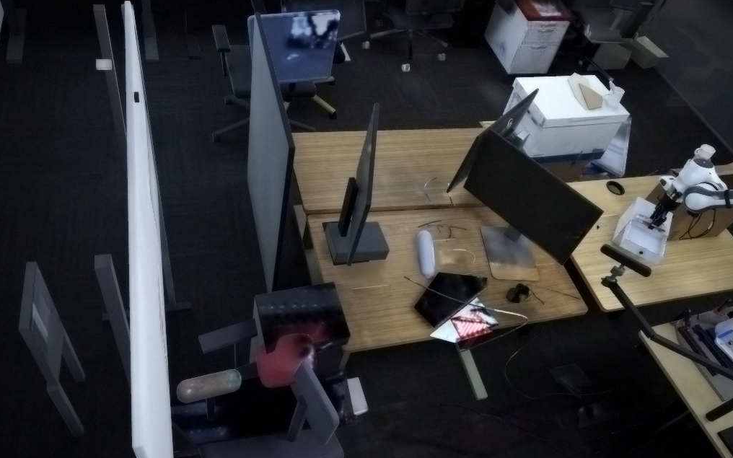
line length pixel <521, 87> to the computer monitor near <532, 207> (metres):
0.91
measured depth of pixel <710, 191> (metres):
1.99
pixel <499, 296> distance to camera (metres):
2.28
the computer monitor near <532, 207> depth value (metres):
2.20
